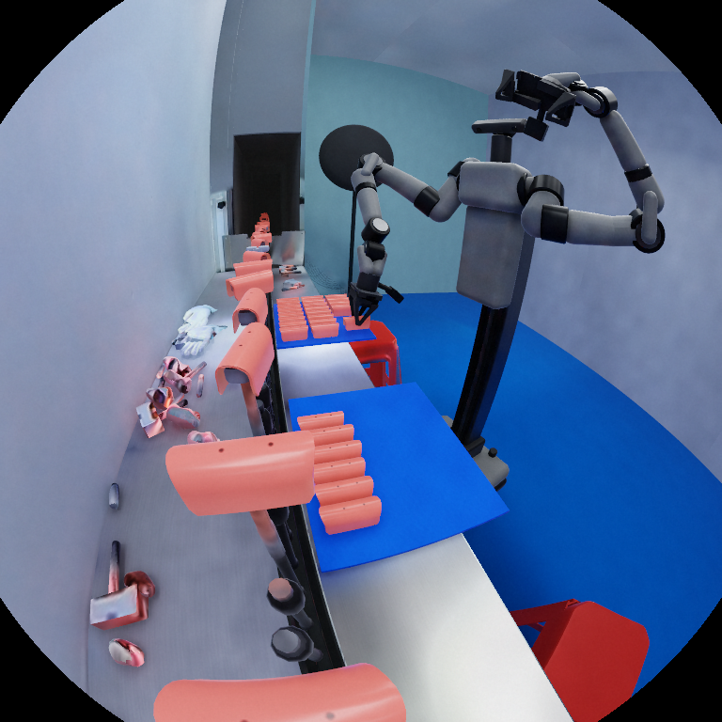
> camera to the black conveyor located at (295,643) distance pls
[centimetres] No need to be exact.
11 centimetres
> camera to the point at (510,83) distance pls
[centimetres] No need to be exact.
31 centimetres
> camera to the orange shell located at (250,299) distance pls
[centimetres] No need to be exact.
32 centimetres
